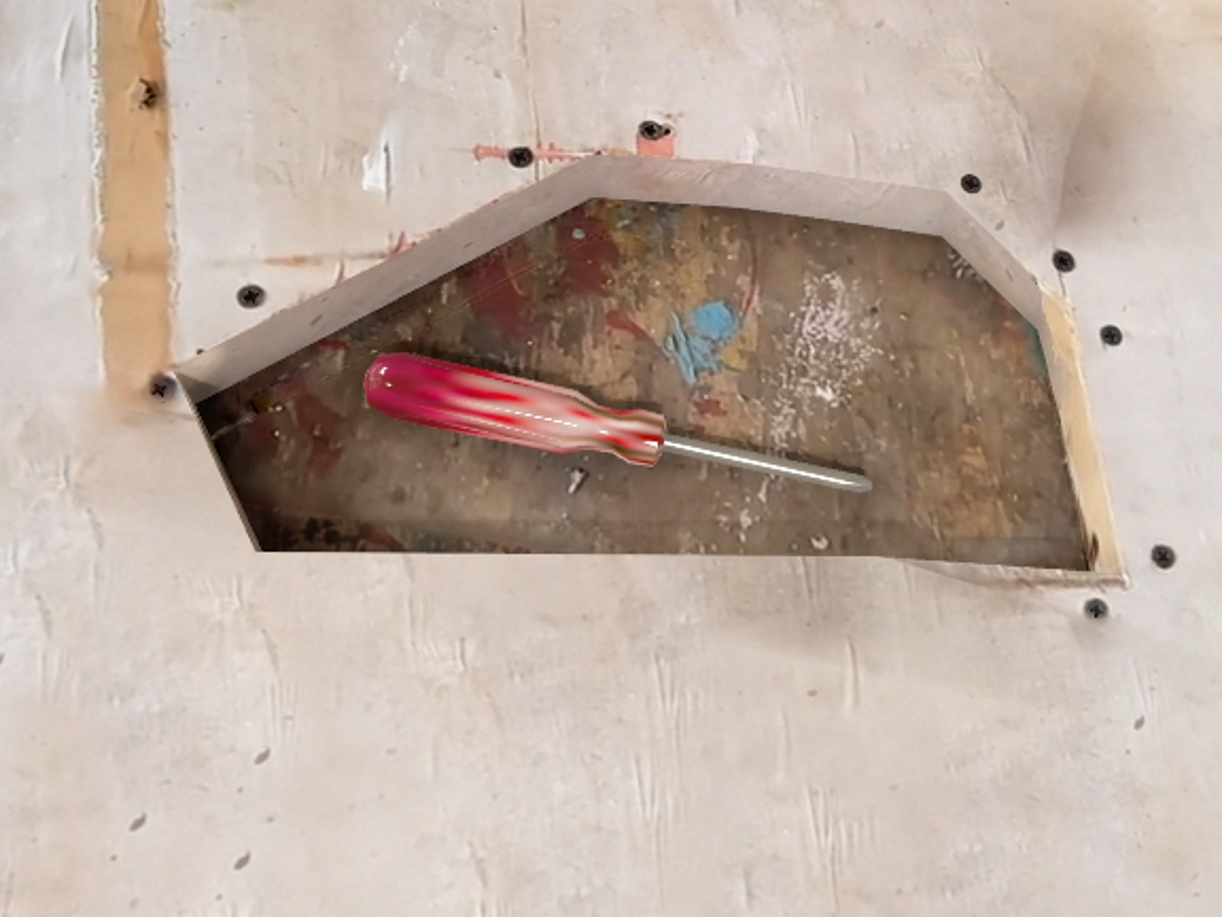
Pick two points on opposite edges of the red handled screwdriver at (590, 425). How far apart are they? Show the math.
Real size ≈ 16.9 cm
Edge pixels: (365, 378), (871, 484)
Size in the image = sqrt((871 - 365)^2 + (484 - 378)^2) = 517 px
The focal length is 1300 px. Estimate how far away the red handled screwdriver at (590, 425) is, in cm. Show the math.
Distance from the camera = focal length * real size / size in the image = 1300 * 16.9 / 517 = 42.5 cm
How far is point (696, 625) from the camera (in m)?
0.40
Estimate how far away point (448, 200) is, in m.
0.43
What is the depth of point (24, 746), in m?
0.35
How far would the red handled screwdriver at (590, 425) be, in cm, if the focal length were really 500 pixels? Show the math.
Distance from the camera = focal length * real size / size in the image = 500 * 16.9 / 517 = 16.3 cm
